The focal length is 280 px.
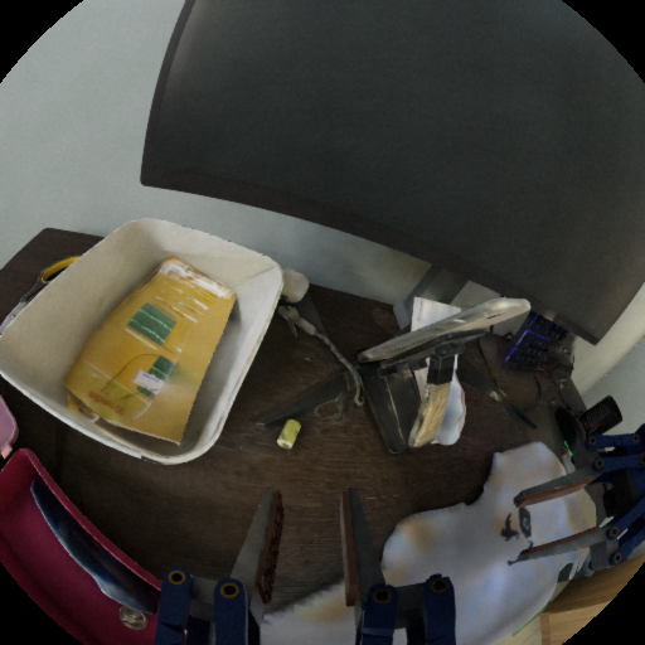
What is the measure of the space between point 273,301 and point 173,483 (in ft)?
0.505

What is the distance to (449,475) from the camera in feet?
0.785

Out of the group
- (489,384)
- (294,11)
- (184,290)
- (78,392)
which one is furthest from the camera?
(489,384)

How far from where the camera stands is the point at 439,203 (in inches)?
7.27

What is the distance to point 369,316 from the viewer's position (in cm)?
38.3

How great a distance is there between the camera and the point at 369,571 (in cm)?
6.6

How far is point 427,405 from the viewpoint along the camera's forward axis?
0.721 ft

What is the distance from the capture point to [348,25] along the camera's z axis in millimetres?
96

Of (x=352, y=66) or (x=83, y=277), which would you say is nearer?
(x=352, y=66)

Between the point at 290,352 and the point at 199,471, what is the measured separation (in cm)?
15.3

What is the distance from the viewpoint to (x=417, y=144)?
15.4 cm

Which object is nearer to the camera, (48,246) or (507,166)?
(507,166)

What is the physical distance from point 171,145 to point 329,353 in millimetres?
251

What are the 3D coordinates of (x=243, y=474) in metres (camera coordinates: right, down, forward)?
(-0.060, 0.116, 0.183)

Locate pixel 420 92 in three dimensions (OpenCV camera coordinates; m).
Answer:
(0.064, -0.150, 0.128)

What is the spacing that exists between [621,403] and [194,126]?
208.0 centimetres

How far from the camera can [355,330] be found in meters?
0.351
